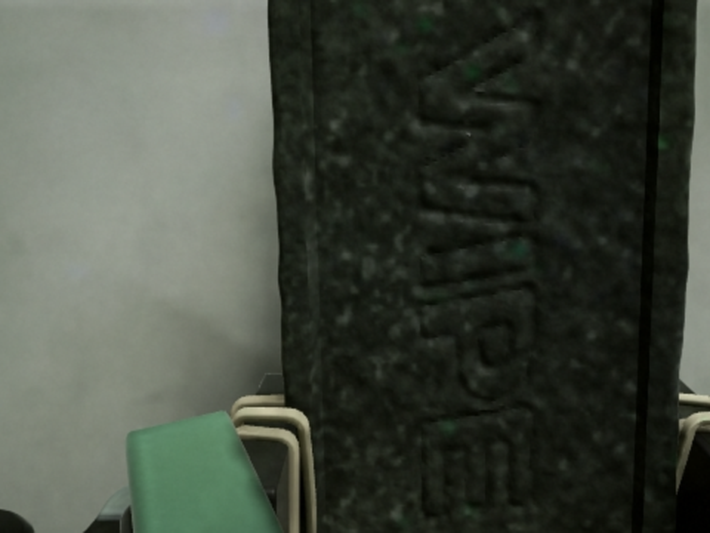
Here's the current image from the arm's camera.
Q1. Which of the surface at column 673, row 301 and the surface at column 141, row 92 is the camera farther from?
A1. the surface at column 141, row 92

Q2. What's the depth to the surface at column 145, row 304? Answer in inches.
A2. 6.0 inches

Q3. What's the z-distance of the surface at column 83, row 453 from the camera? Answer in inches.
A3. 6.2 inches

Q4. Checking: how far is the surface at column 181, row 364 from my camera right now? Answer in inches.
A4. 6.1 inches

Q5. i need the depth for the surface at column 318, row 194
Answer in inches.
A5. 3.8 inches

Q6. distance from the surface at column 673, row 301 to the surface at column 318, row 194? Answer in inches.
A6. 1.7 inches

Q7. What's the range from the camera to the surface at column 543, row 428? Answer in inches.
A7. 3.8 inches

